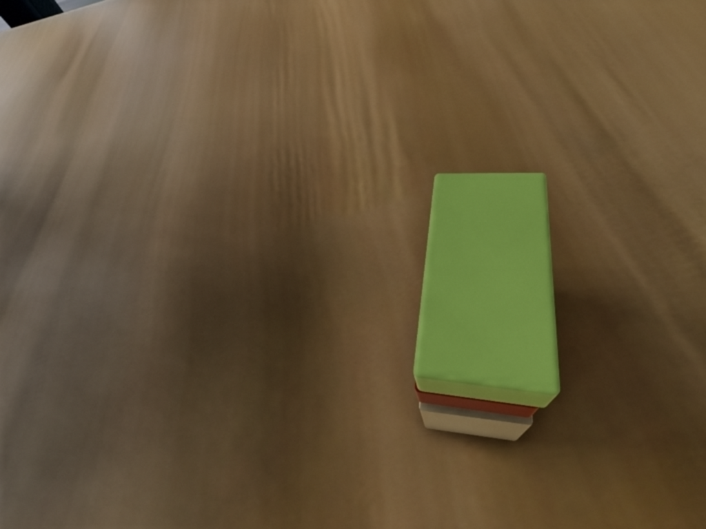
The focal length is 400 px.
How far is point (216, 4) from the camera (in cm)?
34.2
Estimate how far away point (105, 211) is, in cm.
23.3
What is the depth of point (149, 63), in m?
0.312
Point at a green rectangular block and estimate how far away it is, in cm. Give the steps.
Location: (505, 260)
Edge pixels: (486, 173), (486, 400)
Span in pixels = 400 − 173 = 227 px
Physical span ≈ 6.0 cm
Depth = focal length × physical span / span in pixels = 400 × 6.0 / 227 = 10.6 cm
